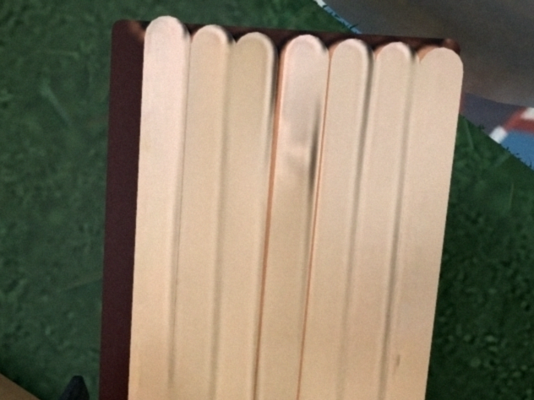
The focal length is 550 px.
1. Describe the move, relative to the hand, that would put the fingertips at the stick-covered red box located at (347,169). Answer in a sentence.
The fingertips need to go 0.001 m left, 0.022 m up and 0.034 m forward.
2. distance from fingertips to the spot at (356,194)? Tell me briefly.
Around 0.036 m to the spot at (356,194).
3. Find the left/right offset of the spot at (117,360) relative to the tips of the gripper. Tell me briefly.
0.051 m left, roughly.
4. How far ahead, along the approach direction, is the spot at (117,360) from the gripper fingers? Tell me briefly.
0.019 m or so.
